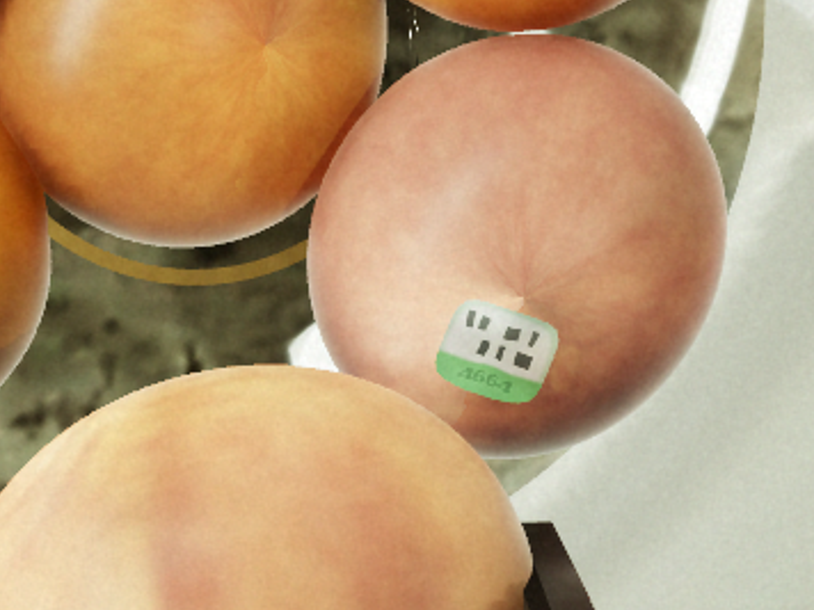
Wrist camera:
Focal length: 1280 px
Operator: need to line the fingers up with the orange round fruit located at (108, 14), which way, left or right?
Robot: Left
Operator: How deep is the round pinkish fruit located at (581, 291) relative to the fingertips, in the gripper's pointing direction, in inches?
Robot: 0.3 in
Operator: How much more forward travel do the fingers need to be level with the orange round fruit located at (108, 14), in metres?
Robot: 0.020 m
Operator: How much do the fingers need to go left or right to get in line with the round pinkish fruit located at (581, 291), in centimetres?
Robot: 4.6 cm right
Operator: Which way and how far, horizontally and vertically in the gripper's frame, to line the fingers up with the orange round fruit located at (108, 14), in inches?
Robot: 0.8 in left, then 3.0 in up
